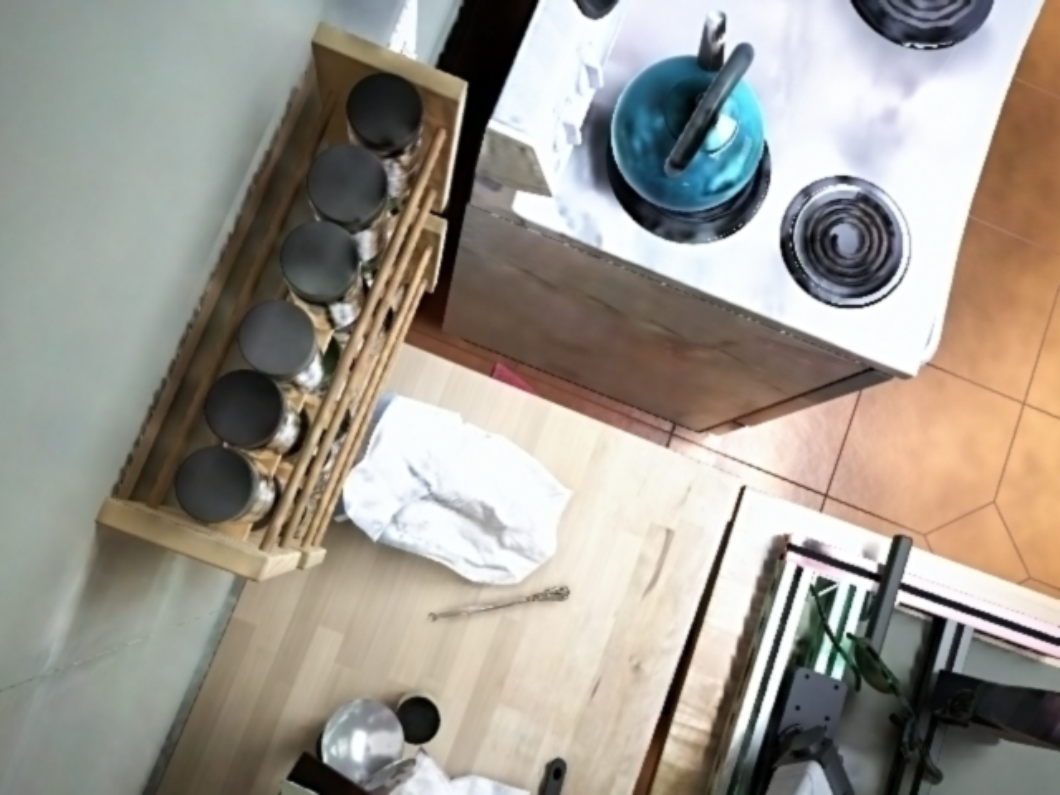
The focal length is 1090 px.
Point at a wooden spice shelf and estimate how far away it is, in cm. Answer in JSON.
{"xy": [342, 53], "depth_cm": 66.4}
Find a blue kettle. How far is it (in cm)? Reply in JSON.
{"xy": [684, 176], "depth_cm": 133.0}
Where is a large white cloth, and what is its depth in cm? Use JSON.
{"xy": [494, 484], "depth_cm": 123.5}
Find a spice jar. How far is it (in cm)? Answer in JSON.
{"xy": [250, 489], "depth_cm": 60.7}
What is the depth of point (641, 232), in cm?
141.8
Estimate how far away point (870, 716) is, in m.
1.417
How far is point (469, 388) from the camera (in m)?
1.366
